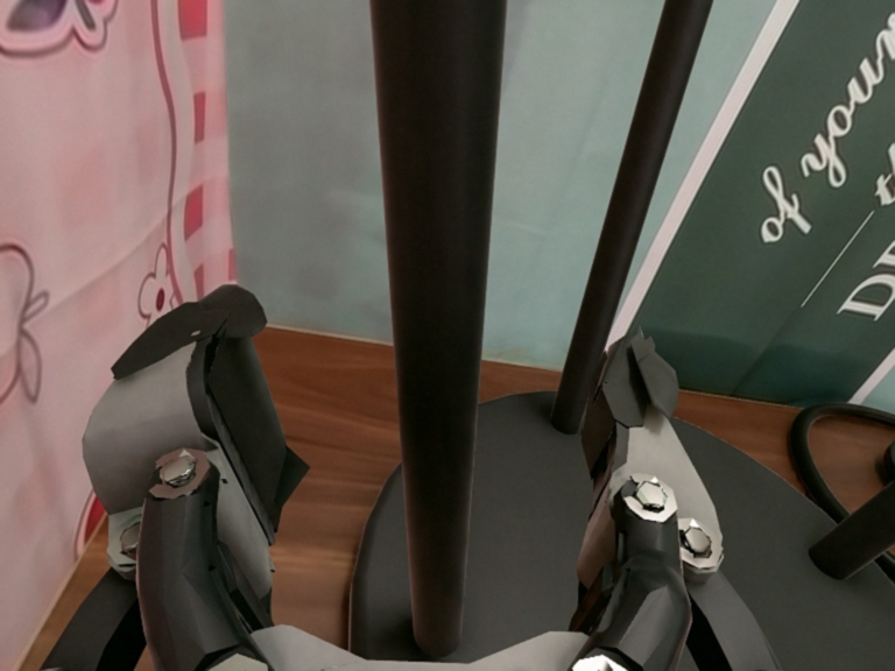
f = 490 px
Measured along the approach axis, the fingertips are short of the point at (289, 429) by 10.7 cm.
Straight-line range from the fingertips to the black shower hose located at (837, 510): 42.5 cm.
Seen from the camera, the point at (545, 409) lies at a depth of 36.0 cm.
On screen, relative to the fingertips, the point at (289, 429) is lower.
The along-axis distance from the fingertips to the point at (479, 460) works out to 7.6 cm.
